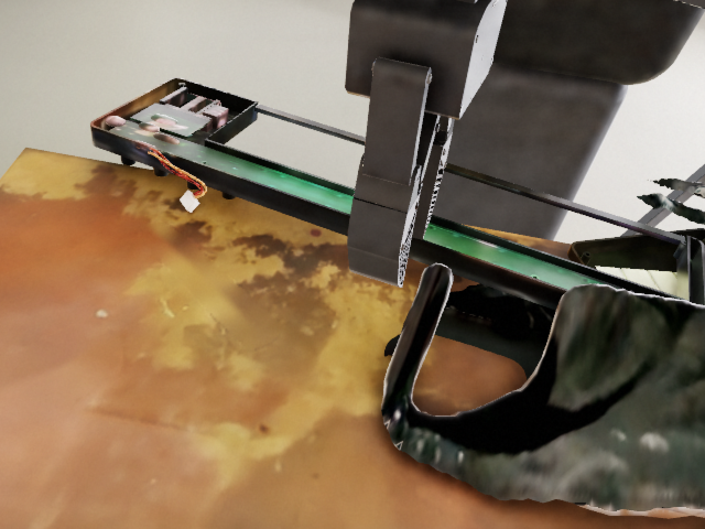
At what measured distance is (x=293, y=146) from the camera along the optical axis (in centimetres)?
180.9

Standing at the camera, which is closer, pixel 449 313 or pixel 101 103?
pixel 449 313

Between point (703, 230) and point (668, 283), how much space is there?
0.093 meters

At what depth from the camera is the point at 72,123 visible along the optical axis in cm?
175.2

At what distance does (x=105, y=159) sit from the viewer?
65.84 inches

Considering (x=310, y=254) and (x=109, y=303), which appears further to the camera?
(x=310, y=254)

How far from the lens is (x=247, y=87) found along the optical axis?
6.479ft

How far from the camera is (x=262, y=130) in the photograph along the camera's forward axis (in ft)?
6.034

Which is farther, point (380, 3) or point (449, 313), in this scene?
point (449, 313)

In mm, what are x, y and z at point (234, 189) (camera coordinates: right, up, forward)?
(-89, 57, 491)

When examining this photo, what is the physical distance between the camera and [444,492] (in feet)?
1.243

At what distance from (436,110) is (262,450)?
21.7cm

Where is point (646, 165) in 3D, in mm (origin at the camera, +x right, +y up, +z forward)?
(855, 288, 1955)

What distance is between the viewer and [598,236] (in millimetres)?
1714

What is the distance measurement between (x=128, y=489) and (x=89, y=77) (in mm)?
1814

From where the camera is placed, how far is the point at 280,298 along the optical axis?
0.460 metres

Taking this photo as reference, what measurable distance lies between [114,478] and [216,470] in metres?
0.056
